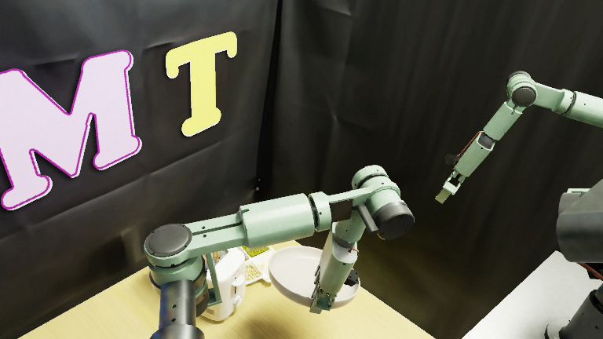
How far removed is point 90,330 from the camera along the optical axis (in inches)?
42.23

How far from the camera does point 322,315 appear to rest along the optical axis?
3.891 ft

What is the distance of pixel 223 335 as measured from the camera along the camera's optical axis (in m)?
1.10

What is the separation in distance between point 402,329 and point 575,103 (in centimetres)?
71.4

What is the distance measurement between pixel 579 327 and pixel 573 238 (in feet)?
0.45

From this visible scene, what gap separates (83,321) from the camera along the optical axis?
1093 mm

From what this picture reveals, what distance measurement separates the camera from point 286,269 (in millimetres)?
990

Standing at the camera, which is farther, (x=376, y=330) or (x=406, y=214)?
(x=376, y=330)

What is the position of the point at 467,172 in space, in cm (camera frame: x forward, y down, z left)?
(107.5, 0.7, -41.8)

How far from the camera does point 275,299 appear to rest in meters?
1.22

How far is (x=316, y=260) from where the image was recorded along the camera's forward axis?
41.47 inches

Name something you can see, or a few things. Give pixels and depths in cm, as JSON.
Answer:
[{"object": "white divided dish", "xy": [264, 278], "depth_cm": 125.3}]

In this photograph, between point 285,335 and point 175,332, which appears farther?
point 285,335

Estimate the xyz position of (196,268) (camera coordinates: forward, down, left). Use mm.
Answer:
(582, 135, 143)

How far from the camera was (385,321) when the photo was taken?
46.88 inches

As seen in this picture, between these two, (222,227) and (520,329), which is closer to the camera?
(520,329)

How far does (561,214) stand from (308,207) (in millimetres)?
310

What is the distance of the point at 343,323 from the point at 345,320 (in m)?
0.01
